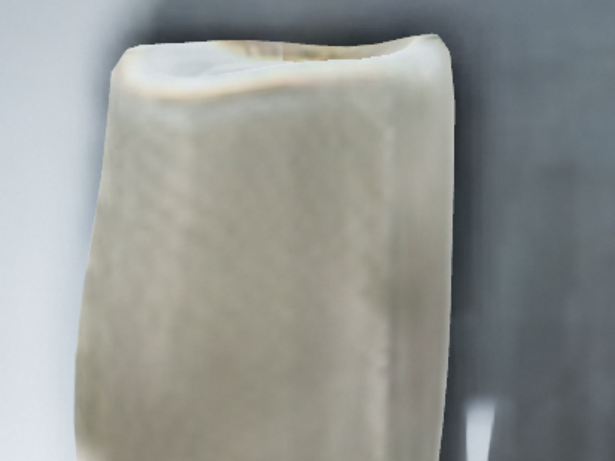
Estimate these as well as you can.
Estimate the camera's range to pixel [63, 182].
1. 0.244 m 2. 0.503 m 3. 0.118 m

3.

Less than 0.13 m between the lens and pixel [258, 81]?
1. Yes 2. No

1.

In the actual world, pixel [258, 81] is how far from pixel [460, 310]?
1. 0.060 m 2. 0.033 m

2.

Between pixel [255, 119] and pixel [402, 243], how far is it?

0.015 m.

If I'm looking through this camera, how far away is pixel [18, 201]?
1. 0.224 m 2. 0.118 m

2.

